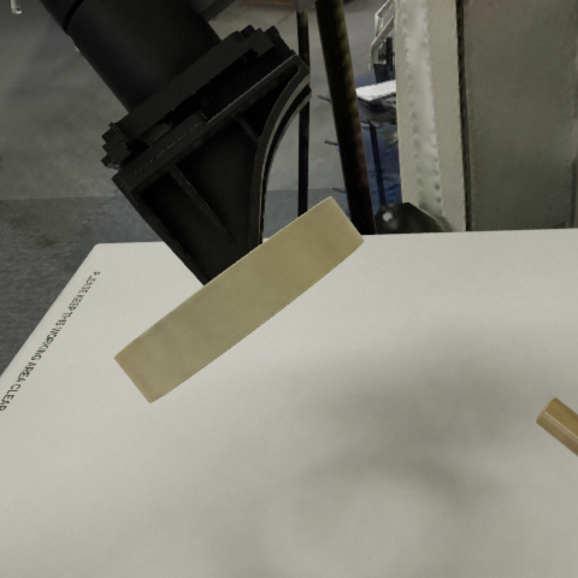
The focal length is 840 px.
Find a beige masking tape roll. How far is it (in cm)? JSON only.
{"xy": [235, 319], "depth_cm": 30.9}
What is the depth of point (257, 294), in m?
0.31
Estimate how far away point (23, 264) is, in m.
2.15
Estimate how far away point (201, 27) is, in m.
0.39
